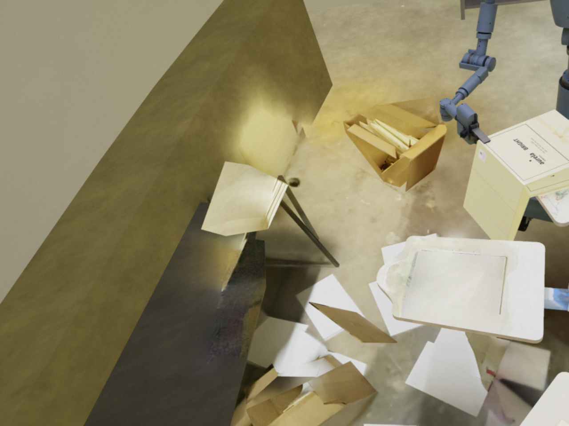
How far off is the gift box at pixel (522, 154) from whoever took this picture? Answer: That's 212 cm.
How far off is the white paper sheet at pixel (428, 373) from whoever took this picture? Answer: That's 273 cm.
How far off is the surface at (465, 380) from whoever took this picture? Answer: That's 266 cm.
